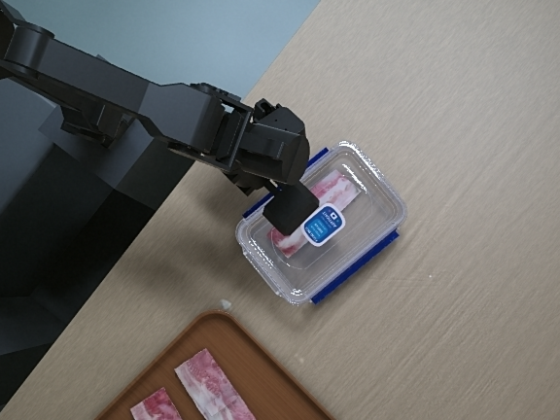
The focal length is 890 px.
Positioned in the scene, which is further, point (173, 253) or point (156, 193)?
point (156, 193)

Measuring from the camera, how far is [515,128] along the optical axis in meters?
1.28

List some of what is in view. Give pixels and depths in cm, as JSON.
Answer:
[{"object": "bacon slice", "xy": [215, 391], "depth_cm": 124.5}, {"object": "brown wooden tray", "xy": [238, 359], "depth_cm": 125.4}]

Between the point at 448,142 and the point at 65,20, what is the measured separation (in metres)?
1.12

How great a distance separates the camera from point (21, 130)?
1.38 meters

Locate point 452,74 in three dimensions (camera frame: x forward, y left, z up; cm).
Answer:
(128.6, -25.0, 19.7)

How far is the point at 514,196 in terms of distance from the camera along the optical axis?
127.0 centimetres

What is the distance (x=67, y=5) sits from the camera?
2063 millimetres

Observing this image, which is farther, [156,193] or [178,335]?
[156,193]

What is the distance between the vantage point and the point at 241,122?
0.98 meters

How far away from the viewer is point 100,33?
6.746 feet

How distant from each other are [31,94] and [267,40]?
0.78 metres

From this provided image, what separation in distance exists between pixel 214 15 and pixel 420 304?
3.434 feet

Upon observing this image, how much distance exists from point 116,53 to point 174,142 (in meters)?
1.16

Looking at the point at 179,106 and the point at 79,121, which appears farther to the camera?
the point at 79,121

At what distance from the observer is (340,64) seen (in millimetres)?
1290

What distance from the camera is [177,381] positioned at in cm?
125.2

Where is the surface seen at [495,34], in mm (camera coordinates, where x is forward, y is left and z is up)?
(1290, -314, 256)
